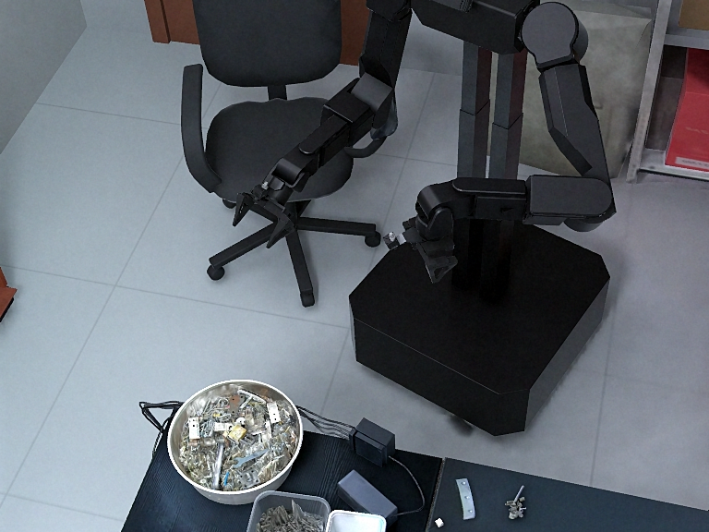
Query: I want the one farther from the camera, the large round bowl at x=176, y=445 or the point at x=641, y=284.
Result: The point at x=641, y=284.
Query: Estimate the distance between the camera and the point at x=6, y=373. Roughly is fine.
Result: 11 feet.
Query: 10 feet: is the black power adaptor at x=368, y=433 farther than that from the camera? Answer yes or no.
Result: No.
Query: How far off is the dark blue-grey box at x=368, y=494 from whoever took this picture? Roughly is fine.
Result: 7 feet.
